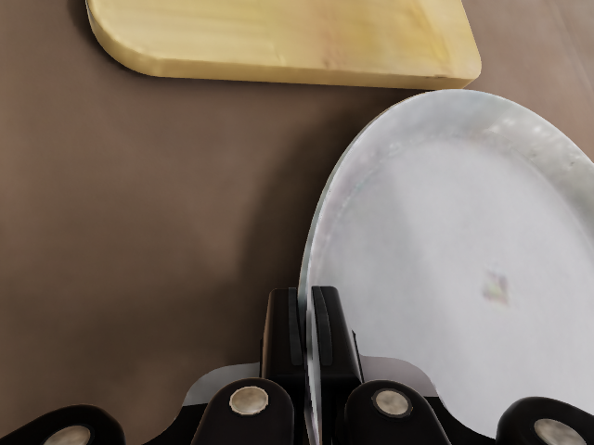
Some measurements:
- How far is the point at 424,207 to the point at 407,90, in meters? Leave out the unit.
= 0.055
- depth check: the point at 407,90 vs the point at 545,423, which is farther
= point at 407,90
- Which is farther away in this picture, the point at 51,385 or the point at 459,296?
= point at 459,296
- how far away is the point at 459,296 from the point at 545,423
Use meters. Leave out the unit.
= 0.091
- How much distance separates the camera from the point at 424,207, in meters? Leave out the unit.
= 0.131
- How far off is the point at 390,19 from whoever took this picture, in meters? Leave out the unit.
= 0.135
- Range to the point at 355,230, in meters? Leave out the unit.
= 0.115
